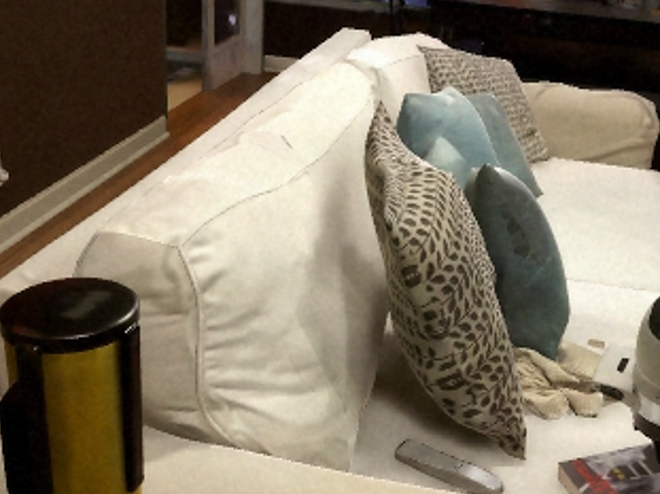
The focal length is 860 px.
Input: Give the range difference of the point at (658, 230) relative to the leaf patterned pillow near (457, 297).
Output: 99.5 centimetres.
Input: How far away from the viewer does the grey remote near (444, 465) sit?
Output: 119.6 centimetres.
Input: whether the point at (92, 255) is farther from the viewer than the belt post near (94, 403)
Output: Yes.
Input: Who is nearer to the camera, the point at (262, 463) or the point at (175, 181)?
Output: The point at (262, 463).
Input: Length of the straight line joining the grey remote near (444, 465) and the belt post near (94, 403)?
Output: 85.9 centimetres.
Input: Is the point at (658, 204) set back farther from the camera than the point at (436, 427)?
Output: Yes.
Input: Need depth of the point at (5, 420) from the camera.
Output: 40.1 centimetres.
